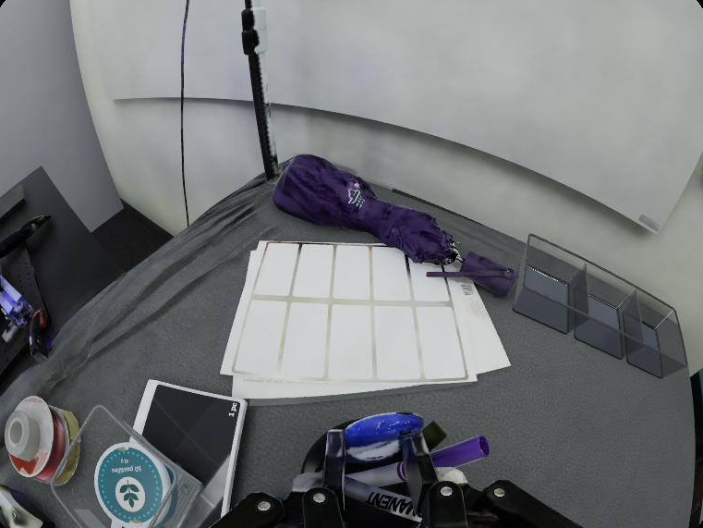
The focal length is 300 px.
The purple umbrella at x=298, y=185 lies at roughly 42 cm from the camera.
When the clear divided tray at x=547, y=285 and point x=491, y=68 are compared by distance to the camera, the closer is point x=491, y=68.
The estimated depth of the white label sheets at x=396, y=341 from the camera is 33 cm.
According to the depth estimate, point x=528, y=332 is 34 cm from the camera.
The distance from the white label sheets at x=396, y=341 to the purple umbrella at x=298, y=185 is 26 cm.
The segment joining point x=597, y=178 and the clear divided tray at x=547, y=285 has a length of 18 cm.
